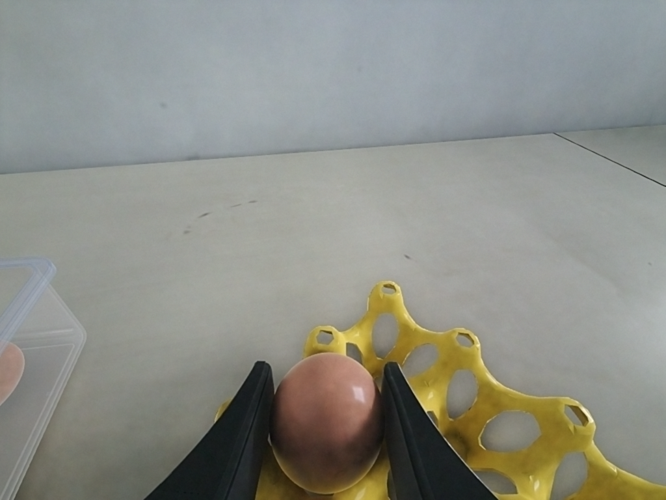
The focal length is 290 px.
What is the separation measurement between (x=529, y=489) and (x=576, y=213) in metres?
0.316

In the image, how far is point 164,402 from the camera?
0.519ft

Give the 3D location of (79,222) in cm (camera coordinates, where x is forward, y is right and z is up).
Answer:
(26.2, -22.9, 2.4)

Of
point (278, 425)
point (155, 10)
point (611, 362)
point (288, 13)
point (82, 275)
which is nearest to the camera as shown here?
point (278, 425)

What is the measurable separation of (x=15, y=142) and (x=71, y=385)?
0.292 metres

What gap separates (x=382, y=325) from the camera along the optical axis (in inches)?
7.93

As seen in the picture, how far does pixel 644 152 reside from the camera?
1.512 ft

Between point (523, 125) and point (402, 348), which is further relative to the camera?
point (523, 125)

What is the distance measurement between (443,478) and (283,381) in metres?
0.055

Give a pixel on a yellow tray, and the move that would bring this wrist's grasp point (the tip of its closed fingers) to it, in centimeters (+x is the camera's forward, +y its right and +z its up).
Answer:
[607,477], offset (0.1, 11.3, -4.0)

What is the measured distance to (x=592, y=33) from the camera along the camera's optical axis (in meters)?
0.401

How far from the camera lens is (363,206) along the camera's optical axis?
30.8 cm

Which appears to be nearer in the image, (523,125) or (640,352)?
(640,352)

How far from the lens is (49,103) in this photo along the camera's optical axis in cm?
28.5

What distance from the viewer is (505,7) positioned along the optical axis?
34.7 centimetres

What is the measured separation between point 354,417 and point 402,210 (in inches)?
9.67

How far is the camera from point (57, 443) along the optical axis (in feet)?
0.466

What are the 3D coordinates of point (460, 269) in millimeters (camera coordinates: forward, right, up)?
(247, 108, -16)
